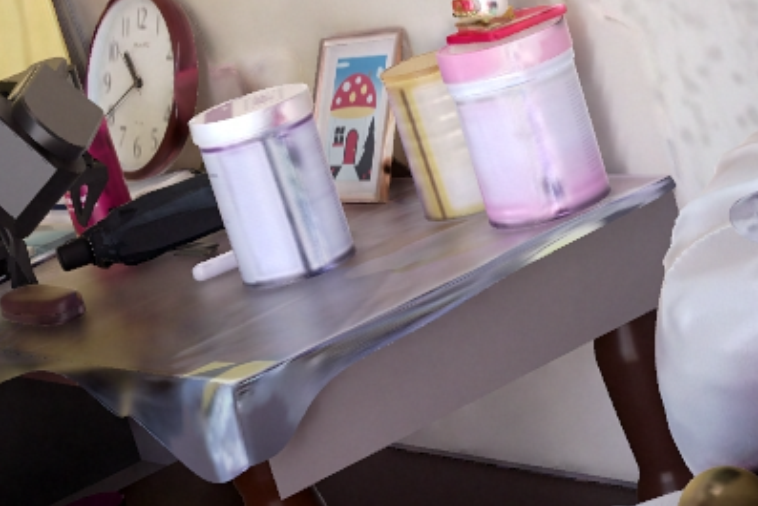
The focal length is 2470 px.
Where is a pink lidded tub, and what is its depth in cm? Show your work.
Pixel: (533, 146)
Opposite edges: (511, 74), (556, 219)
Size in pixels = sqrt((556 - 511)^2 + (219 - 74)^2) = 152 px
Physical size ≈ 15.4 cm
Distance = focal length * physical size / size in pixels = 2470 * 15.4 / 152 = 250.2 cm
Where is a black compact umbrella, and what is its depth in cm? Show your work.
Pixel: (155, 212)
Opposite edges: (127, 202), (148, 261)
Size in pixels = sqrt((148 - 127)^2 + (261 - 202)^2) = 63 px
Physical size ≈ 7.5 cm
Distance = focal length * physical size / size in pixels = 2470 * 7.5 / 63 = 294.0 cm
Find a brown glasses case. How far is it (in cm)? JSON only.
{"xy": [21, 300], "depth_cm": 277.4}
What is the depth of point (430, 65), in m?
2.594
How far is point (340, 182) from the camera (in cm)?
286.5
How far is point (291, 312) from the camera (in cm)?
245.6
